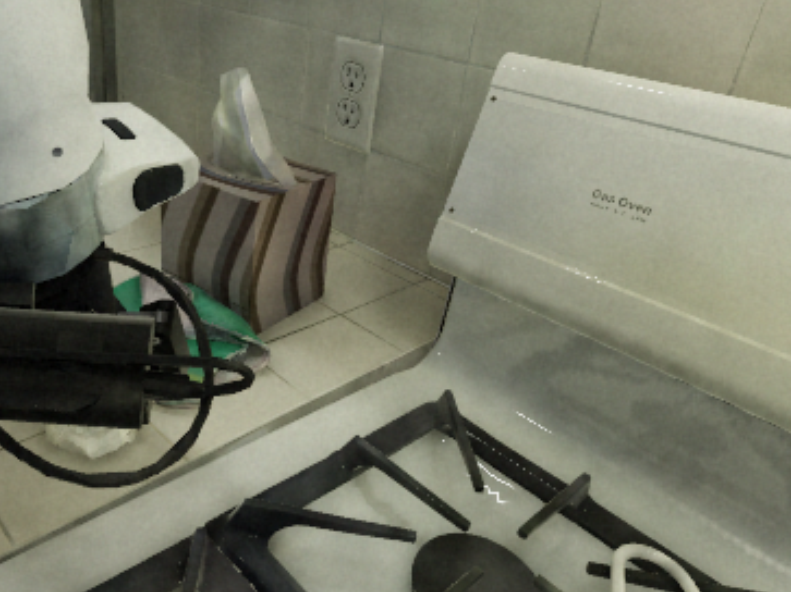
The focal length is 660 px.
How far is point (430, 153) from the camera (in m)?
0.674
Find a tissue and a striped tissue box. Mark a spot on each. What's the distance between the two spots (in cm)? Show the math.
Tissue: pixel (236, 118), depth ≈ 56.1 cm
Striped tissue box: pixel (284, 262), depth ≈ 57.7 cm
Difference across the image ≈ 12.8 cm
Depth difference = 57.7 - 56.1 = 1.6 cm
Distance = √(difference across the image² + depth difference²) = √(12.8² + 1.6²) = 12.9 cm
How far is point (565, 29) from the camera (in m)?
0.543
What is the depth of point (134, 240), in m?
0.734
